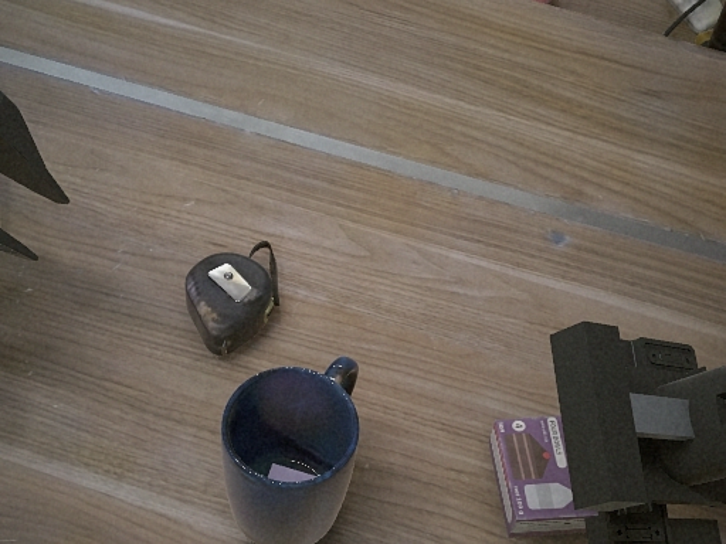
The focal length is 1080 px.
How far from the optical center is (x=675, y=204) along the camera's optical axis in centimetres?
92.3

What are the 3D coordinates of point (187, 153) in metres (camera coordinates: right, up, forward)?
(-0.147, 0.100, 0.906)

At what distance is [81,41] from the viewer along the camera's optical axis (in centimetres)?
97.8

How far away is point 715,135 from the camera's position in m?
0.980

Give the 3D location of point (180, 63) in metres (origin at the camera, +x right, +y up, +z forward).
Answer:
(-0.164, 0.189, 0.973)

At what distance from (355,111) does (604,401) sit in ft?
1.609

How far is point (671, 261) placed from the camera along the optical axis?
88.3cm

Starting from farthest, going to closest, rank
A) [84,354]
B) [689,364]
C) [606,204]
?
[606,204]
[84,354]
[689,364]

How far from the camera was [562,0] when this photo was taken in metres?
1.270

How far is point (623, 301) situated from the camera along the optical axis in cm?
85.3

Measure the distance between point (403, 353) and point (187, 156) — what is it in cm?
25.8

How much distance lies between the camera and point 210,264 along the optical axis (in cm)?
79.1

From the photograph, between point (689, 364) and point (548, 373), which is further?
point (548, 373)

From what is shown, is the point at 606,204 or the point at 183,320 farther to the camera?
the point at 606,204

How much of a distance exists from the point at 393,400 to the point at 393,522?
9.4 cm

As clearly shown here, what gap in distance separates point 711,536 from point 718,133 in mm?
470

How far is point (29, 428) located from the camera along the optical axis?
73.8 centimetres
